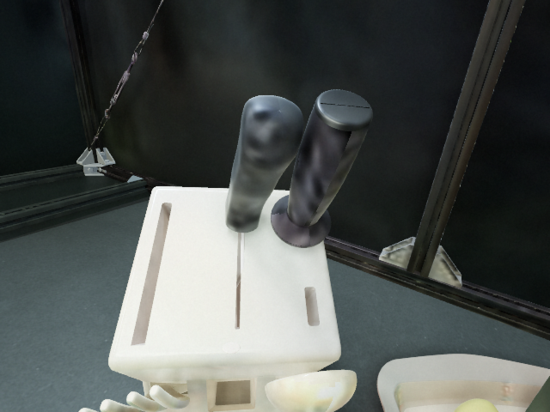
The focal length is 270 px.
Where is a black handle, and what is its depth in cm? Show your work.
Location: (322, 170)
Edge pixels: (296, 159), (345, 178)
Size in the image = sqrt((345 - 296)**2 + (178 - 159)**2) = 53 px
Actual size ~ 1.5 cm
Distance = focal length * actual size / size in the image = 270 * 1.5 / 53 = 7.6 cm
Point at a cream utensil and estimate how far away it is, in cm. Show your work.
Location: (283, 396)
Edge pixels: (265, 390), (354, 390)
Size in the image = 354 - 265 = 89 px
Actual size ~ 2.7 cm
Distance = focal length * actual size / size in the image = 270 * 2.7 / 89 = 8.2 cm
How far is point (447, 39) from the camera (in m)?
0.225
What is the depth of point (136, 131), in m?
0.480
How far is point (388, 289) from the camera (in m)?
0.274
